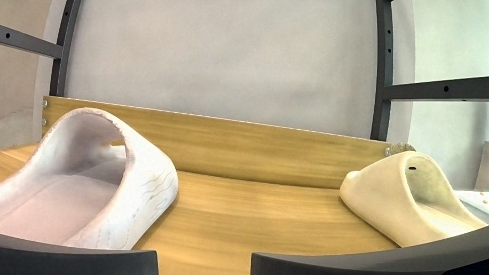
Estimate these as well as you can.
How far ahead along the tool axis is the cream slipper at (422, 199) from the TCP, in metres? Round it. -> 0.13 metres
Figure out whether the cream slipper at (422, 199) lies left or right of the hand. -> right
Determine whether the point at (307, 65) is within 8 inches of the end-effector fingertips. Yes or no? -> no
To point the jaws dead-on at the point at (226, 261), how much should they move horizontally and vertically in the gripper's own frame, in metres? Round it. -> 0.01 metres to the right; 0.03 metres down
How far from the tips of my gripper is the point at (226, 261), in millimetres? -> 74 millimetres
